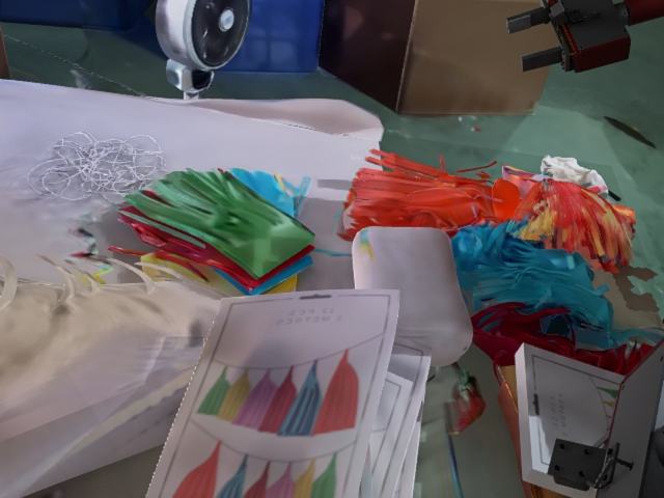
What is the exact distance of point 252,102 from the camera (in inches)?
46.30

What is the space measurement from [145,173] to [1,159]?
21.3 cm

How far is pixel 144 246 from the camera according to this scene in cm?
91.7

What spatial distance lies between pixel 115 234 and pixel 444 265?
16.80 inches

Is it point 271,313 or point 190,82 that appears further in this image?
point 190,82

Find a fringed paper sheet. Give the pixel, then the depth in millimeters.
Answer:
[203,199], 955 millimeters

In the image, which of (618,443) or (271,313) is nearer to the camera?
(618,443)

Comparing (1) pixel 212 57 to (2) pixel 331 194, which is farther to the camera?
(1) pixel 212 57

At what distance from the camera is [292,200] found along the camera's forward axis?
1.02 metres

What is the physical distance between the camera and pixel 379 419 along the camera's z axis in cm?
62.3

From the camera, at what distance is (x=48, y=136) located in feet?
3.55

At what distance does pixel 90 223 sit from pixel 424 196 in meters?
0.47

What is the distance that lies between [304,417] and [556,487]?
246 millimetres

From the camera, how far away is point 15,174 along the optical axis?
3.285 feet

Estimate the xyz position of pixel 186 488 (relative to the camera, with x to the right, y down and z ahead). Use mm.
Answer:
(-106, 173, 514)

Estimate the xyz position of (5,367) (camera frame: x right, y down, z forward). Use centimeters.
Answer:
(-29.3, 10.7, 63.6)

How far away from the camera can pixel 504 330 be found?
2.705ft

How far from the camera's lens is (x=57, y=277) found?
85.8 cm
